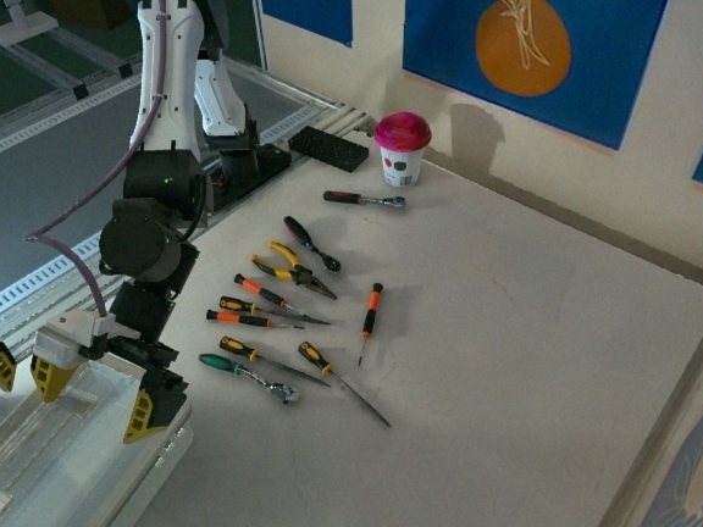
> Which is nearer to the camera, would you say: the black bar at (x=350, y=157) or the yellow handled pliers at (x=302, y=272)? Return JSON.
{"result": "yellow handled pliers"}
> Can you tell how far the orange black screwdriver at (x=280, y=303) is from the camera in centimeters? Return JSON.
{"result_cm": 88.1}
> What depth does the camera see the spot at pixel (x=482, y=384) at in centimeters? Return JSON.
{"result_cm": 78.8}
